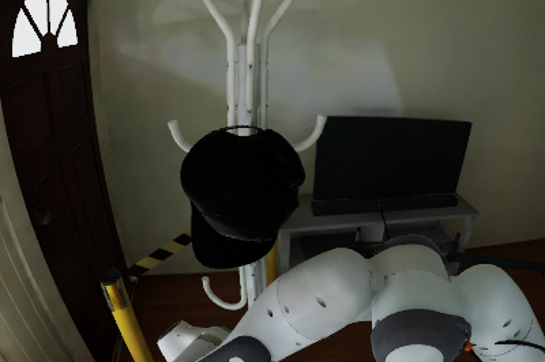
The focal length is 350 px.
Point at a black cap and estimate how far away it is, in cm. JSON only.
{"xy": [256, 172], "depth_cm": 47.5}
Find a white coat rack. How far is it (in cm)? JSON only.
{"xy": [255, 61], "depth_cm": 53.5}
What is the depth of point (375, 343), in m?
0.382
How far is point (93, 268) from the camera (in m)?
1.519
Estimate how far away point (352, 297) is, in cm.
40.8
